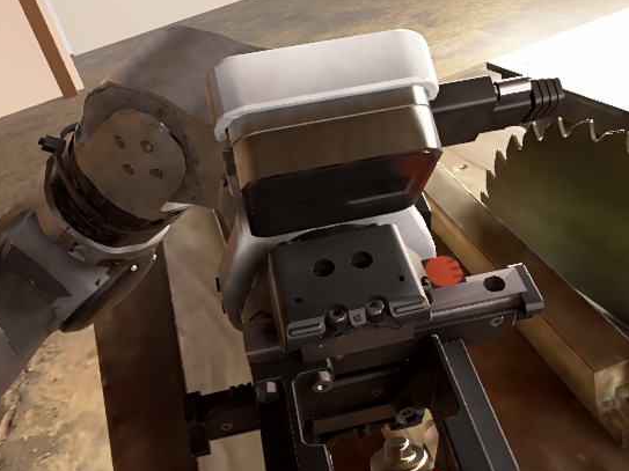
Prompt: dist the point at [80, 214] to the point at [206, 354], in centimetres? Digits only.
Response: 22.4

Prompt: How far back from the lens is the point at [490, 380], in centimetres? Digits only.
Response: 45.6

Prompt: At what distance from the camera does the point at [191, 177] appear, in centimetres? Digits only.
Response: 26.4

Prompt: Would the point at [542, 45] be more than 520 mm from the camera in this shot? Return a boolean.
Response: true

